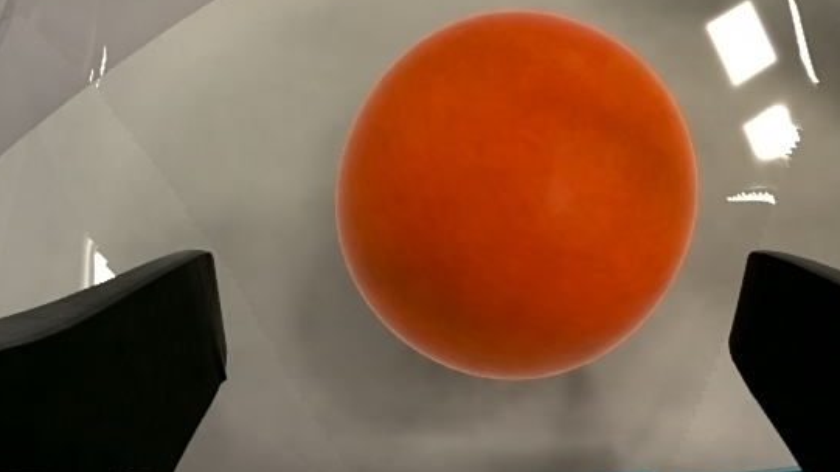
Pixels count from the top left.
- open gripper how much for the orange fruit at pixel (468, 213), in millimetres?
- That'd be about 65 millimetres.
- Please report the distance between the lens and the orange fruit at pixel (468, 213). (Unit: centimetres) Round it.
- 9 centimetres, roughly.
